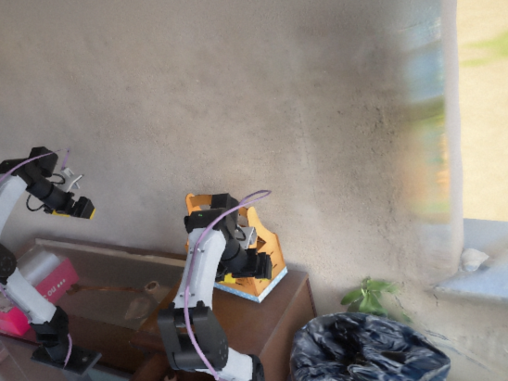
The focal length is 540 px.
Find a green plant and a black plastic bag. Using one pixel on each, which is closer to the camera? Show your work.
Green plant: pixel (374, 304), depth ≈ 153.5 cm
Black plastic bag: pixel (393, 375), depth ≈ 131.0 cm
Compare the depths: 131.0 < 153.5
Closer: black plastic bag
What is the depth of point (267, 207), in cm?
156.4
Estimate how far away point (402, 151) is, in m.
1.261
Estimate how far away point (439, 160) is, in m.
1.272
